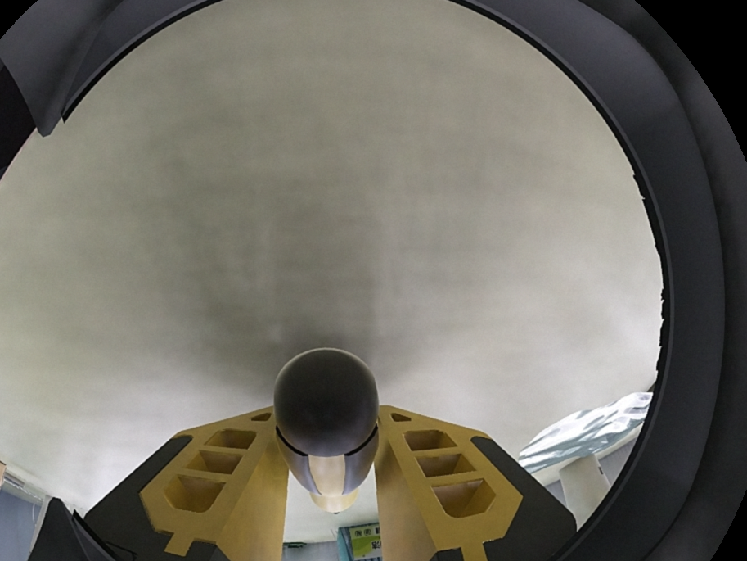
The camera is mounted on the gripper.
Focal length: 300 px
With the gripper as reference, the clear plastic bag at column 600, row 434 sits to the right.
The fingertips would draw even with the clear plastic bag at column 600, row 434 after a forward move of 4.6 centimetres.
